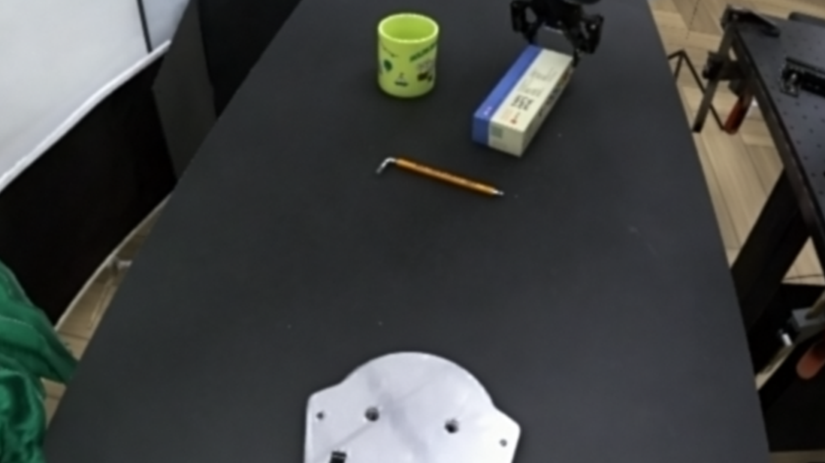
To pick up the yellow green mug at x=396, y=51, how wide is it across? Answer in cm. Answer in a sentence.
The yellow green mug at x=396, y=51 is roughly 8.3 centimeters across.
Could you tell me how long the yellow green mug at x=396, y=51 is in the real world? Answer in cm. Answer in a sentence.
The maximum extent of the yellow green mug at x=396, y=51 is roughly 12.5 centimeters.
Compare the silver metal mounting plate at x=428, y=435 with the yellow green mug at x=396, y=51: which one is closer to the camera? Answer in a sentence.
Of the two, the silver metal mounting plate at x=428, y=435 and the yellow green mug at x=396, y=51, the one nearest the camera is the silver metal mounting plate.
